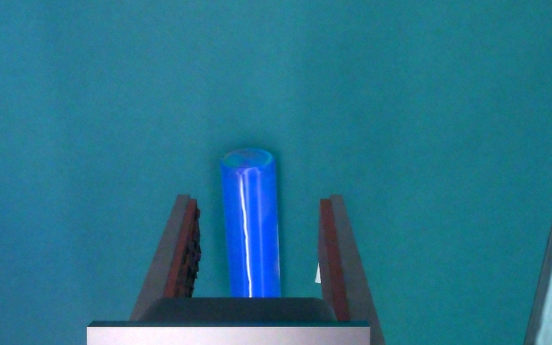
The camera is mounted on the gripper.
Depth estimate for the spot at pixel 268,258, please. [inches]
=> Close to 8.1in.
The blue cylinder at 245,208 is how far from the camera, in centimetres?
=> 19.5cm from the camera.
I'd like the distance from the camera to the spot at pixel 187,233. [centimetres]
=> I'd estimate 15.6cm.
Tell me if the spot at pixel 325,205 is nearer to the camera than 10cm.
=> nope
